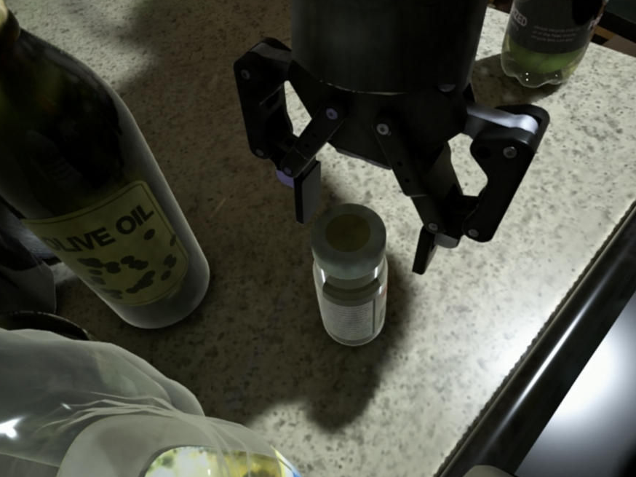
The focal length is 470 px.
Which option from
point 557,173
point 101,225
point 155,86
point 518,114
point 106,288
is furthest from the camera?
point 155,86

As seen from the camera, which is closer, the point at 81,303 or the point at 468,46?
the point at 468,46

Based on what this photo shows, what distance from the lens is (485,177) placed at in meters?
0.415

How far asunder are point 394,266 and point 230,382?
152 millimetres

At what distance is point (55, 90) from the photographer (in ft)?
0.682

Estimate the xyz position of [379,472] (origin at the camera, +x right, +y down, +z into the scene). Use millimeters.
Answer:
(38, 146, 297)

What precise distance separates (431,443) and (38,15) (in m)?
0.712

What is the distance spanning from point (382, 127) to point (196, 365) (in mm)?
232

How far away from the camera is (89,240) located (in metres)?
0.257

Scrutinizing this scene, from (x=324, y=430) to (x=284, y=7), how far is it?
49.7 centimetres

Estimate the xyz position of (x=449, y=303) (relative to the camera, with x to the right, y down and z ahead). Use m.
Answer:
(0.097, 0.048, 0.355)

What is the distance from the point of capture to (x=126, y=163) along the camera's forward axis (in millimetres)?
243

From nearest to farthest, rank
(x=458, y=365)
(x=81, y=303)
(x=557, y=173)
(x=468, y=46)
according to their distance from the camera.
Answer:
(x=468, y=46) → (x=458, y=365) → (x=81, y=303) → (x=557, y=173)

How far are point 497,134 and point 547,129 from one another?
0.294 metres

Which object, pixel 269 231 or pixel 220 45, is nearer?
pixel 269 231

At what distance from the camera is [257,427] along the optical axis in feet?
1.041

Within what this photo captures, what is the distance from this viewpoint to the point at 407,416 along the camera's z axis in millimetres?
314

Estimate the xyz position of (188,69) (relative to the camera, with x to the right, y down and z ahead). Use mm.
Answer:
(-149, -193, 538)

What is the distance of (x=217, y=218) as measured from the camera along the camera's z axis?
417 millimetres

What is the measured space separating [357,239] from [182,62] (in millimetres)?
399

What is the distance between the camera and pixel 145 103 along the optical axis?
0.513 m

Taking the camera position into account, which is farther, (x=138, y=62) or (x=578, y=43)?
(x=138, y=62)

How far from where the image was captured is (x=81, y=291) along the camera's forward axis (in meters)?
0.388
